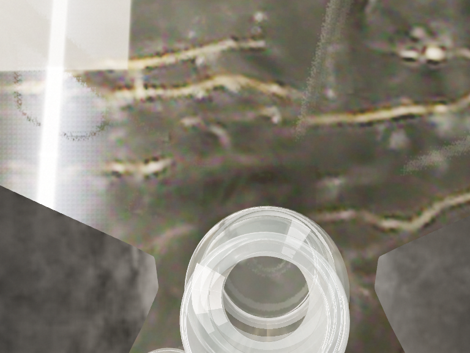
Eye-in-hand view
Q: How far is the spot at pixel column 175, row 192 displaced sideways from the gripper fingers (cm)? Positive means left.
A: +3.8
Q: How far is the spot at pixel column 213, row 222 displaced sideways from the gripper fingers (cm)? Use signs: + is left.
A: +2.2
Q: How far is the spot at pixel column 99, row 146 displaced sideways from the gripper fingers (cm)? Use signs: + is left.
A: +7.2
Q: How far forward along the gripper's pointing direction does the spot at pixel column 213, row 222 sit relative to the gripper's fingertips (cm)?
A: 4.3
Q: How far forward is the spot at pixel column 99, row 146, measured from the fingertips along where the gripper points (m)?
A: 0.059
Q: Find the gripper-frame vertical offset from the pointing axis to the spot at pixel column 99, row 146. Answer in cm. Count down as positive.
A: -2.1
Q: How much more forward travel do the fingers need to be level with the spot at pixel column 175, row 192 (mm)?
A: 49
